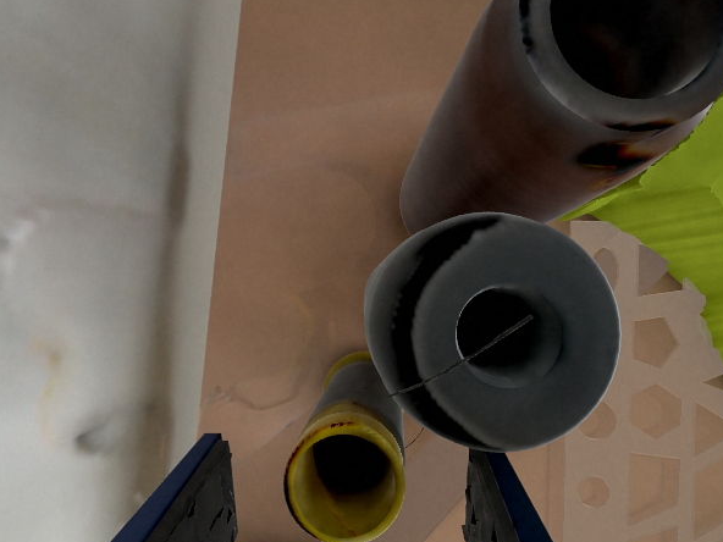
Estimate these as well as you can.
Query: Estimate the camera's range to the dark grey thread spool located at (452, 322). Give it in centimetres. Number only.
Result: 4.2
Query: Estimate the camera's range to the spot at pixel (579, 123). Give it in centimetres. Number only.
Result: 4.7
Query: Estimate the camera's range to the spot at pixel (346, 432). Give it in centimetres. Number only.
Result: 8.1
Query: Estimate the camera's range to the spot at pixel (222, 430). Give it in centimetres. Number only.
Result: 16.3
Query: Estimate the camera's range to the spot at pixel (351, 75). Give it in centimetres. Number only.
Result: 16.7
